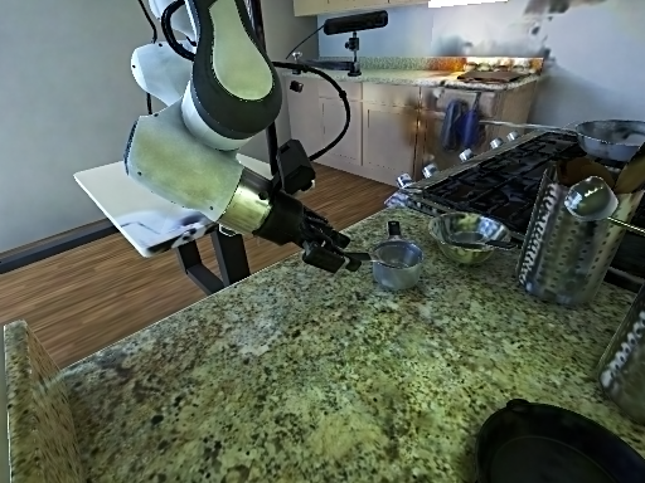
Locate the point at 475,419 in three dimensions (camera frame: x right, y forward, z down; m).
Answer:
(0.170, 0.379, 0.198)

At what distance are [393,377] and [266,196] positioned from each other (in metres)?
0.281

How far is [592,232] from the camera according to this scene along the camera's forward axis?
45.1 cm

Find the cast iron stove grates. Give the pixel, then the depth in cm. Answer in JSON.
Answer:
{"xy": [529, 181], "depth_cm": 84.6}

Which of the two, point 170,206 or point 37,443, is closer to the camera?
point 37,443

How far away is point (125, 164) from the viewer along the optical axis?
1.291ft

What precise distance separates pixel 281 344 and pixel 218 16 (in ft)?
1.340

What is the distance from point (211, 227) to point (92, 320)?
59.83 inches

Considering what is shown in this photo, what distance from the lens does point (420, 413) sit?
38.9 cm

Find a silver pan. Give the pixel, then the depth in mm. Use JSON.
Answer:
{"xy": [605, 132], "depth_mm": 1042}

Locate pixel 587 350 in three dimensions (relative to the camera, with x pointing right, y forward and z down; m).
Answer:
(0.348, 0.447, 0.143)

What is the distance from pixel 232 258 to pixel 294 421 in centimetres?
75.9

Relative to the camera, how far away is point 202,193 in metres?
0.417

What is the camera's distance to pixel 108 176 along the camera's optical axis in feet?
3.899

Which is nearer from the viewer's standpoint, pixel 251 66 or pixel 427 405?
pixel 251 66

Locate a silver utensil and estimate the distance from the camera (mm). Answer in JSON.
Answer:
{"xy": [591, 199], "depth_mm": 337}

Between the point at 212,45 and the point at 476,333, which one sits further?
the point at 476,333

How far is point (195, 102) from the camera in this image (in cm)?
36.5

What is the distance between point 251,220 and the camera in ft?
1.465

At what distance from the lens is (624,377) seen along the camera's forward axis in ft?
1.201
